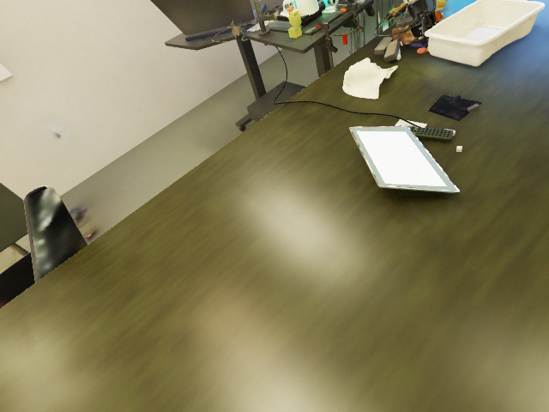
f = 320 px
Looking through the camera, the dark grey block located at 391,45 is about 1.4m away.
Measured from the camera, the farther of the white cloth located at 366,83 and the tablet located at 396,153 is the white cloth.
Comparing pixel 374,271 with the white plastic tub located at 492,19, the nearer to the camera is pixel 374,271.
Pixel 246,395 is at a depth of 0.7m.
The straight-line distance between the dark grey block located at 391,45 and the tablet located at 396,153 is 0.8m.
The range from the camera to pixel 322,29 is 1.6m.
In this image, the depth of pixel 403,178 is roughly 0.9m.
